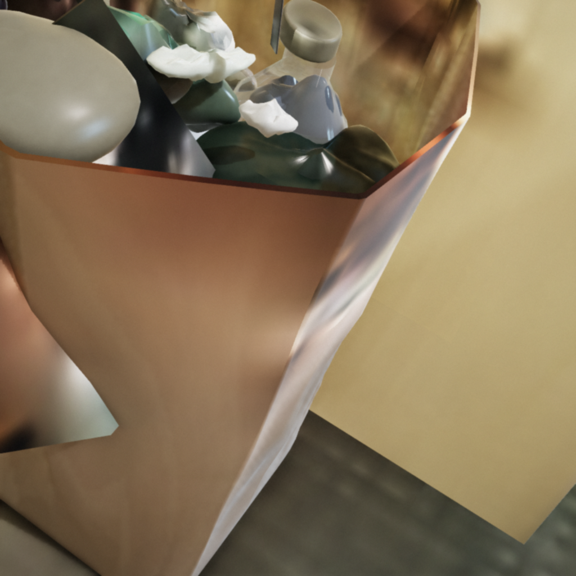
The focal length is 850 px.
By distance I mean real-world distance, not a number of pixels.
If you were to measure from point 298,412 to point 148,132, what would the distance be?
0.679 ft

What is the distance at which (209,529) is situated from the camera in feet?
1.540

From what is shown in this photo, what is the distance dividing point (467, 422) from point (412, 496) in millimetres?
89

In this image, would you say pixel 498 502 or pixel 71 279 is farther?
pixel 498 502

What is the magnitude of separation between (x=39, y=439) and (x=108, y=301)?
0.079 metres

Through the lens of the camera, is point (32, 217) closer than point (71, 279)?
Yes

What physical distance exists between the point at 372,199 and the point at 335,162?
12.3 cm

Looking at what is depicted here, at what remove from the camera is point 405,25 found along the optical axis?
1.410 feet

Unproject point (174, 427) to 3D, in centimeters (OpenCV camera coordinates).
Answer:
(-5.1, 6.3, 38.3)

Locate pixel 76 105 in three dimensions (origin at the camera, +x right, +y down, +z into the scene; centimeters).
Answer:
(-6.7, -5.8, 27.2)

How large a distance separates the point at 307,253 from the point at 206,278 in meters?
0.037

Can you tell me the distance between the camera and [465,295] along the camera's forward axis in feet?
1.747

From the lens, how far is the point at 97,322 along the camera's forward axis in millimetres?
325

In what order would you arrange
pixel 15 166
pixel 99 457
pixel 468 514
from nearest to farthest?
1. pixel 15 166
2. pixel 99 457
3. pixel 468 514

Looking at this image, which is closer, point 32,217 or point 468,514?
point 32,217

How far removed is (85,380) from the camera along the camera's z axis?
1.192 ft

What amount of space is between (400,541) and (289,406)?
252 millimetres

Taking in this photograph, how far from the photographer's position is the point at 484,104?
1.483 feet

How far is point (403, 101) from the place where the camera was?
0.456 meters

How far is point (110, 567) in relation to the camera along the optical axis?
1.752 ft

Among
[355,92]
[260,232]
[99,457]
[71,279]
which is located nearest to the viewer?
[260,232]

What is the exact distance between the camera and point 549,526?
2.149 feet

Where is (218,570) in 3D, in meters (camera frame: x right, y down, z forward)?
(-0.047, 0.192, 0.577)
